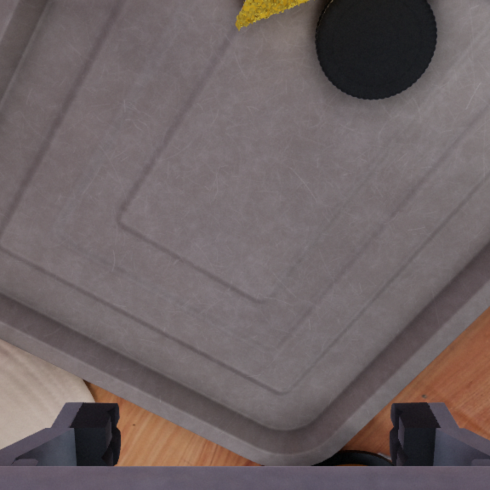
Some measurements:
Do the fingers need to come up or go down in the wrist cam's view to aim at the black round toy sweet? Up
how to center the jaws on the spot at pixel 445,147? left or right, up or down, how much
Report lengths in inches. 3.3 inches to the right; 2.7 inches up
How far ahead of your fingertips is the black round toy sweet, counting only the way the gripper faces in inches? Around 3.8 inches
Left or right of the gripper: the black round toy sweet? Right
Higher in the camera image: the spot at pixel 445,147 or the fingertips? The spot at pixel 445,147
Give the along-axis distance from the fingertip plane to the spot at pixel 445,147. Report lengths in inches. Around 4.7 inches
